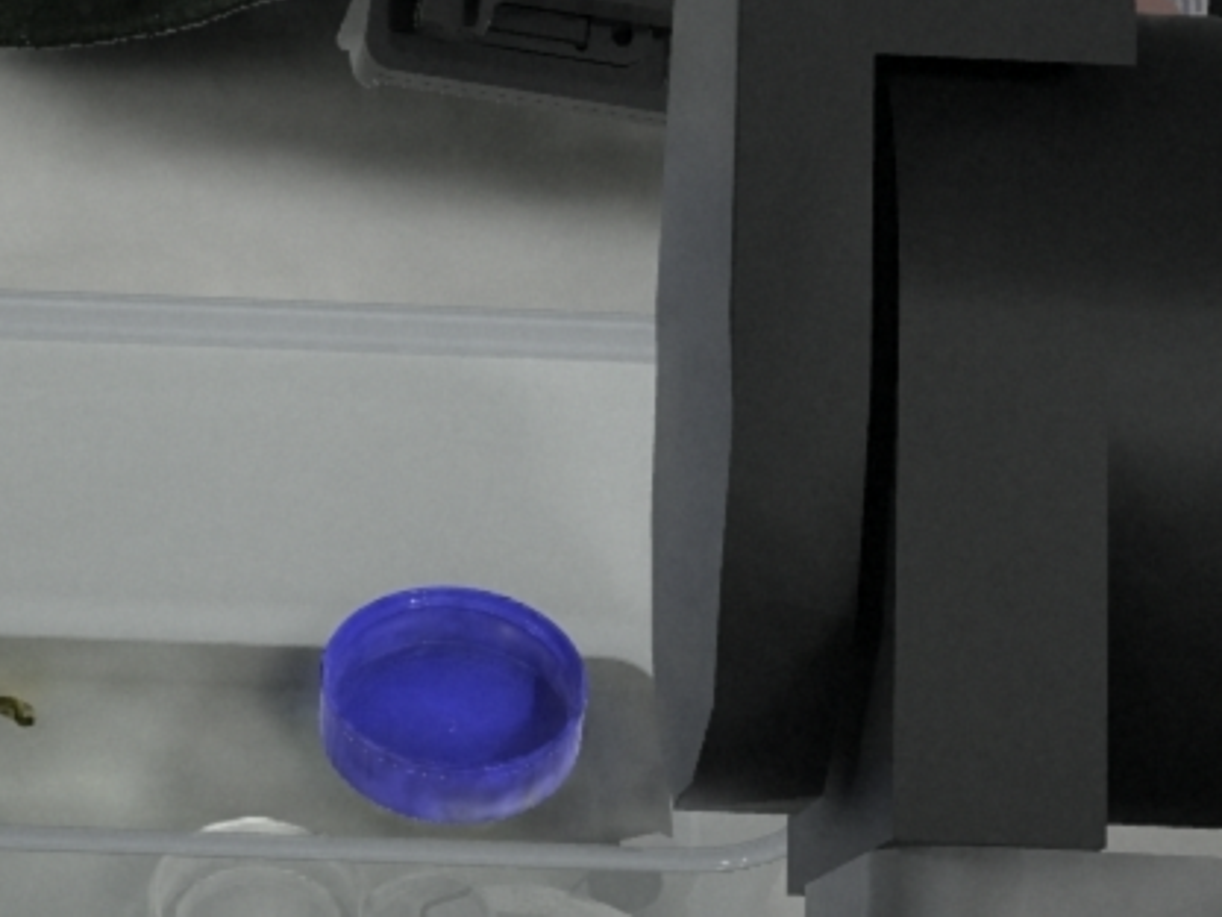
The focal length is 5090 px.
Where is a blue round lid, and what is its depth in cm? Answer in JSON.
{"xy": [494, 736], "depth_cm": 76.5}
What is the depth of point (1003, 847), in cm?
35.6
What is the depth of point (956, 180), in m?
0.366
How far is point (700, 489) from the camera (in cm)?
37.9
